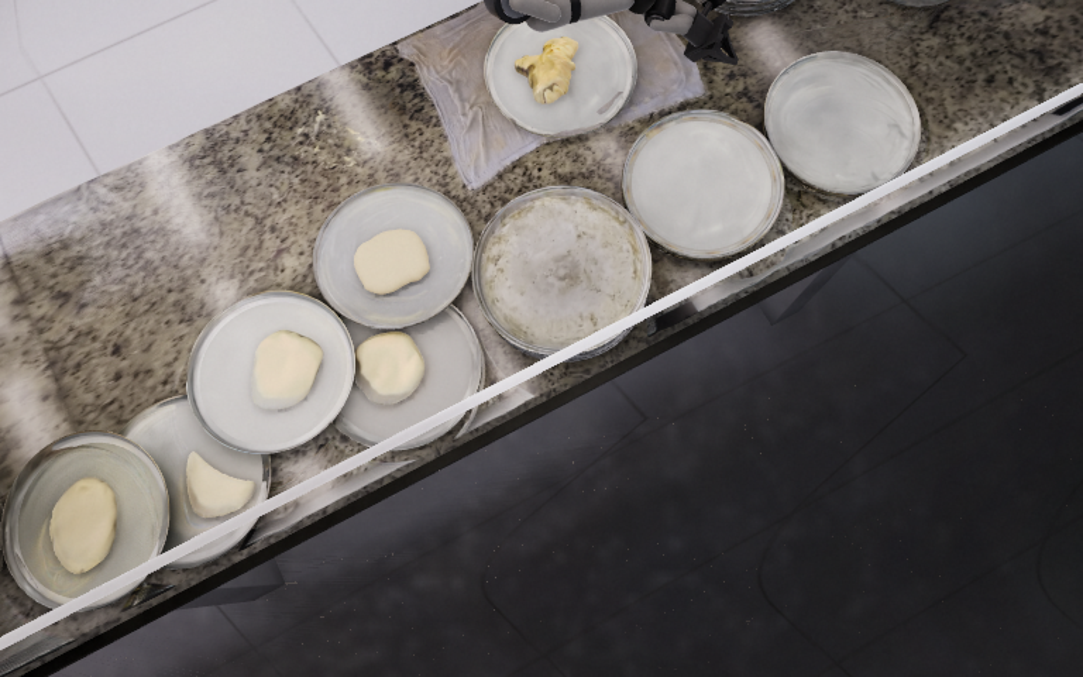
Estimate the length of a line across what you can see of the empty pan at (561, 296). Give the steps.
Actual size ≈ 37.5 cm
Edges: (478, 305), (638, 222)
Size in pixels = √((638 - 478)² + (305 - 222)²) = 180 px
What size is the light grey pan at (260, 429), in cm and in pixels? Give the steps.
Actual size ≈ 35.2 cm
Edges: (208, 433), (331, 310)
Size in pixels = √((331 - 208)² + (433 - 310)²) = 174 px
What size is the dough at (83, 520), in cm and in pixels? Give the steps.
Actual size ≈ 18.2 cm
Edges: (83, 478), (83, 572)
Size in pixels = 572 - 478 = 94 px
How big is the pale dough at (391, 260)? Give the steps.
Actual size ≈ 15.4 cm
Edges: (358, 276), (424, 245)
Size in pixels = √((424 - 358)² + (276 - 245)²) = 73 px
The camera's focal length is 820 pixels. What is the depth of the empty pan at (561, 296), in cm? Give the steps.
Distance = focal length × actual size / size in pixels = 820 × 37.5 / 180 = 170.8 cm
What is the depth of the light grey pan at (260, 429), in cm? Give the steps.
Distance = focal length × actual size / size in pixels = 820 × 35.2 / 174 = 165.9 cm
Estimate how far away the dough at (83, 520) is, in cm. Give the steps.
Distance = focal length × actual size / size in pixels = 820 × 18.2 / 94 = 158.8 cm
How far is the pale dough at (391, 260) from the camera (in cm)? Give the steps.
Distance = focal length × actual size / size in pixels = 820 × 15.4 / 73 = 173.0 cm
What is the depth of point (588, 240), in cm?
172.1
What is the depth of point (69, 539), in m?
1.616
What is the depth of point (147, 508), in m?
1.633
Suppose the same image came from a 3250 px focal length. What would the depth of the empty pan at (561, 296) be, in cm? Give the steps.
Distance = focal length × actual size / size in pixels = 3250 × 37.5 / 180 = 677.1 cm
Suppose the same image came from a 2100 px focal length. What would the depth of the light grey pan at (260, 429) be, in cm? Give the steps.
Distance = focal length × actual size / size in pixels = 2100 × 35.2 / 174 = 424.8 cm
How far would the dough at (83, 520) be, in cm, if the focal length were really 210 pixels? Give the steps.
Distance = focal length × actual size / size in pixels = 210 × 18.2 / 94 = 40.7 cm
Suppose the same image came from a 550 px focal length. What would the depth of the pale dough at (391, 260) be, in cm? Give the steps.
Distance = focal length × actual size / size in pixels = 550 × 15.4 / 73 = 116.0 cm
